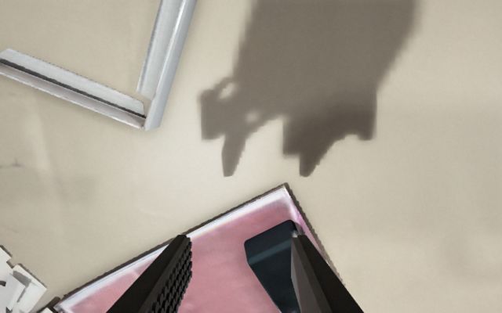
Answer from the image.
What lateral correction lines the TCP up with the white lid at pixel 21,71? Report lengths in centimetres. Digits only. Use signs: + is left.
15.1
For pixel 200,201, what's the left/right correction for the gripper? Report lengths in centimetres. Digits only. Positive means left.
3.6
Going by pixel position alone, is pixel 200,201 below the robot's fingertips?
no
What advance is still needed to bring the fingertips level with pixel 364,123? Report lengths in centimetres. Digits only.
6.7
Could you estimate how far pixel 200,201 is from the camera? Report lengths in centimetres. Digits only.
20.8
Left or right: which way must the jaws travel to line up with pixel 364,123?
right
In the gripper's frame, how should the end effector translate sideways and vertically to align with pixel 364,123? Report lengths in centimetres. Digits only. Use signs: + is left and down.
-8.6, -6.7
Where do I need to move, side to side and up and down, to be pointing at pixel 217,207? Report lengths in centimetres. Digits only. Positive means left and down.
2.2, -0.1
